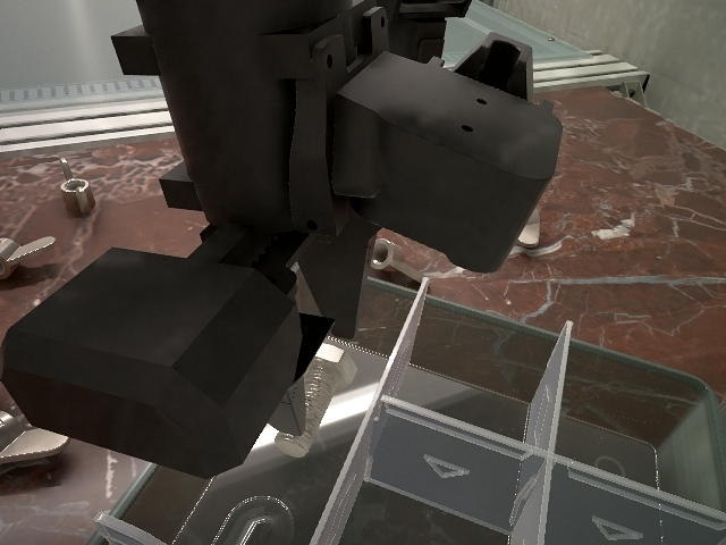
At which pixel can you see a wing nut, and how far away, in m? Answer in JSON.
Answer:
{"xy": [391, 262], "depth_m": 0.324}

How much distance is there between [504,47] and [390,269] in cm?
18.1

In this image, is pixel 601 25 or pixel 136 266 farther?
pixel 601 25

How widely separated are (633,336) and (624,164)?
23.2cm

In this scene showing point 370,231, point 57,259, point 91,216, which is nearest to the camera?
point 370,231

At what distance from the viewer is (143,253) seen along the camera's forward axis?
13.9 centimetres

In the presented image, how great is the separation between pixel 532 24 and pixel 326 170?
2.696 feet

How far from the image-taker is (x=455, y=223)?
13.9 cm

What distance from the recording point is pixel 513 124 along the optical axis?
0.481 feet

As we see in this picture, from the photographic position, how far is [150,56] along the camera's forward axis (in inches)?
5.57

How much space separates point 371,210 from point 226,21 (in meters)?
0.06

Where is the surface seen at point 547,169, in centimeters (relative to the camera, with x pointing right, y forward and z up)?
(4.5, 13.2, 2.5)

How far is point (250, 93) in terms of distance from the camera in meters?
0.14

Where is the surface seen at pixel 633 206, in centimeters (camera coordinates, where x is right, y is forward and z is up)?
(21.5, 43.3, 5.3)

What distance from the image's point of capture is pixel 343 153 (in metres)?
0.14

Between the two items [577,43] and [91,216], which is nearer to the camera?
[91,216]

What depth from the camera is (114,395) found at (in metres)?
0.11

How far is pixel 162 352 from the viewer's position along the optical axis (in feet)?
0.35
